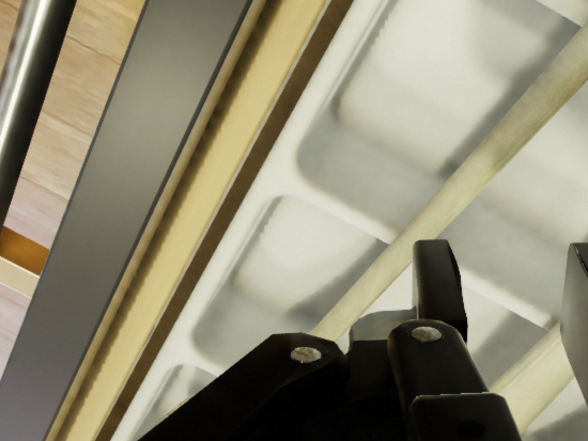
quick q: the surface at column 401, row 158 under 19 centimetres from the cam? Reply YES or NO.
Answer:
NO.
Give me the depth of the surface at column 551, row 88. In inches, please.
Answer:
8.5 inches.
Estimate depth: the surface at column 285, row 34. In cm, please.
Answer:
19.0 centimetres.
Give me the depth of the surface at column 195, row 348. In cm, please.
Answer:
31.5 centimetres.
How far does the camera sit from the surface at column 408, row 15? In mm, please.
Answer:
268 millimetres.
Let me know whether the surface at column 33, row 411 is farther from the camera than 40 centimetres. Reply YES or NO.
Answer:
NO.
